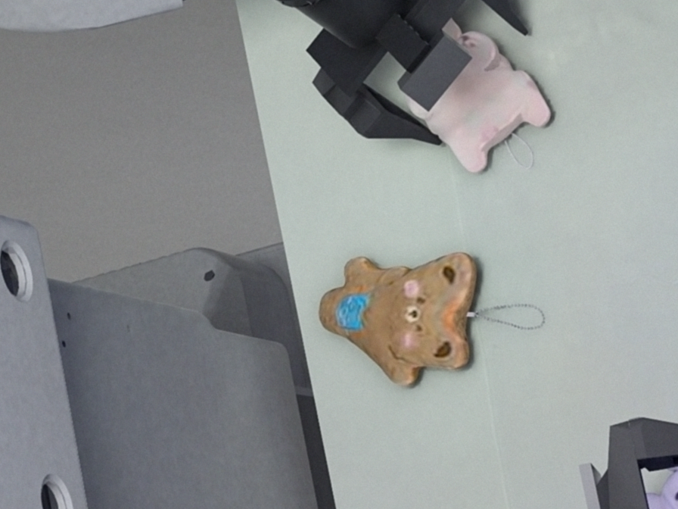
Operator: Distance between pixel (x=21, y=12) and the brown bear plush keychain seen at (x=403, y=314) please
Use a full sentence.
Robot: distance from pixel (x=21, y=12) to the brown bear plush keychain seen at (x=403, y=314) is roughly 0.32 metres
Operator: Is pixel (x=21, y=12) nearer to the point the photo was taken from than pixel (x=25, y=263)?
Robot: nope
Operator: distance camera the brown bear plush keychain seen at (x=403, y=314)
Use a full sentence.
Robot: The range from the camera to the brown bear plush keychain seen at (x=403, y=314) is 1.72 metres.
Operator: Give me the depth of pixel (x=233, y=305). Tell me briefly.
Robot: The range from the camera to pixel (x=233, y=305) is 2.22 metres.
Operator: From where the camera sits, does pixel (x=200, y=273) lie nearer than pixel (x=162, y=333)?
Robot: nope
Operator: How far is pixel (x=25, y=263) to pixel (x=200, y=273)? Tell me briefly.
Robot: The estimated distance from pixel (x=200, y=273) to pixel (x=25, y=263) is 0.87 metres.
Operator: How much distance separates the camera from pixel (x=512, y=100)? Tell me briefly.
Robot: The z-distance from the camera to pixel (x=512, y=100) is 1.73 metres.
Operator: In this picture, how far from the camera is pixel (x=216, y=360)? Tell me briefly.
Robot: The range from the camera to pixel (x=216, y=360) is 1.71 metres.
